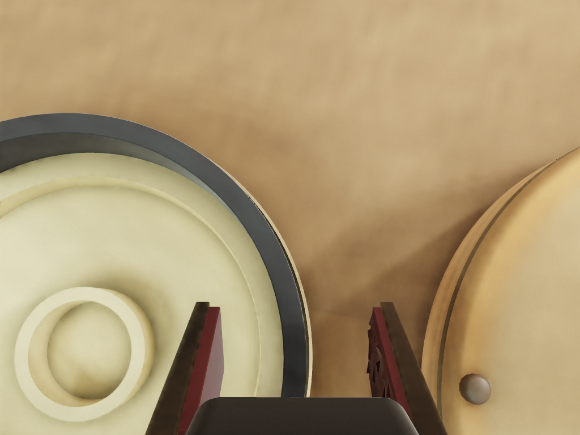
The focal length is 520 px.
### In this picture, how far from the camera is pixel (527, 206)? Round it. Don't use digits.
six inches

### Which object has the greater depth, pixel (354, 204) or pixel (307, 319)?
pixel (354, 204)

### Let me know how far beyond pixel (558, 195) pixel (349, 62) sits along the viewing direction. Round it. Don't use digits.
two inches

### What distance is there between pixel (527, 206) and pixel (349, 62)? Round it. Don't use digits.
four inches

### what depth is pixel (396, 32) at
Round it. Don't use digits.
nine inches

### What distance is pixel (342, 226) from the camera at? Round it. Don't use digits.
eight inches

